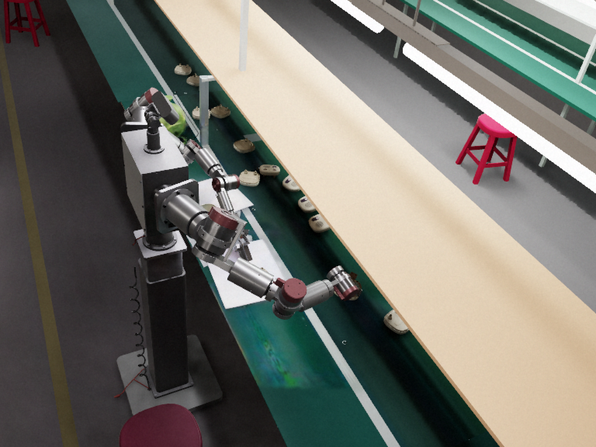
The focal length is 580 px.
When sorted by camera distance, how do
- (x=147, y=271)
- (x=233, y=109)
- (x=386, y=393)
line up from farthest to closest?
(x=233, y=109)
(x=147, y=271)
(x=386, y=393)

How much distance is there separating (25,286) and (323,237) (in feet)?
5.797

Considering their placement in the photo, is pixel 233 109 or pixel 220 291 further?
pixel 233 109

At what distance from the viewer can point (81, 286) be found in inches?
130.24

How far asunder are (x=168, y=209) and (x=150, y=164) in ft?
0.583

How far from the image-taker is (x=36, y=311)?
3.139 meters

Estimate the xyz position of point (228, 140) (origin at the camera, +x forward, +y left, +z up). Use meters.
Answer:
(3.279, 0.392, 0.471)

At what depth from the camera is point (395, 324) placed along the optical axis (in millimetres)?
2298

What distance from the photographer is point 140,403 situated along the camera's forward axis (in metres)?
2.731

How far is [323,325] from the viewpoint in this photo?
2.273m

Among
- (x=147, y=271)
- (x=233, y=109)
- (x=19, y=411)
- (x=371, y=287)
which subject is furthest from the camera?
(x=233, y=109)

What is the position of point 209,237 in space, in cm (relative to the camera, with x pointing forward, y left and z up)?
(176.9, 26.8, -4.4)

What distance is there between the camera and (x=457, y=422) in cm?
201.1

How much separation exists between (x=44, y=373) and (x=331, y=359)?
155.4 centimetres

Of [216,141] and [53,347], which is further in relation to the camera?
[216,141]

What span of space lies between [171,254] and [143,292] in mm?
283

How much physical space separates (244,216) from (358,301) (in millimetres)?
708

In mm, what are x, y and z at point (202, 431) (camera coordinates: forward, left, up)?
(2693, 441, -967)

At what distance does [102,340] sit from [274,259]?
3.746ft

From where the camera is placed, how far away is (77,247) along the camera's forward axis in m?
3.548

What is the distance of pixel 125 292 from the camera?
3.309 meters

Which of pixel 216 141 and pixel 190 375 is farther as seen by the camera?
pixel 216 141

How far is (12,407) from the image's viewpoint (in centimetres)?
269.2
